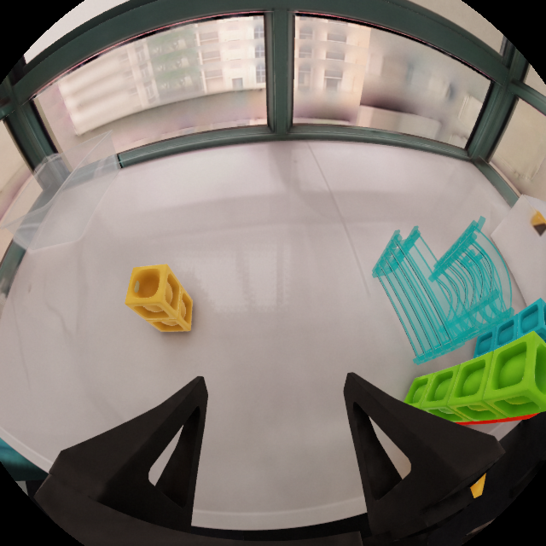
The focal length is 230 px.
Q1. Depth ordering question: the yellow cube at (154, 281) in front of the clear plastic storage box at (84, 169) relative to the camera? Yes or no?
A1. Yes

Q2. If I'm looking through this camera, how far away is the green cube at (431, 400), in centimetres? Number only.
A2. 16.7

Q3. Which would the camera see as farther away: point (150, 292) or point (136, 461)?
A3. point (150, 292)

Q4. Of point (362, 457) and point (169, 308), which has the smaller depth?
A4. point (362, 457)

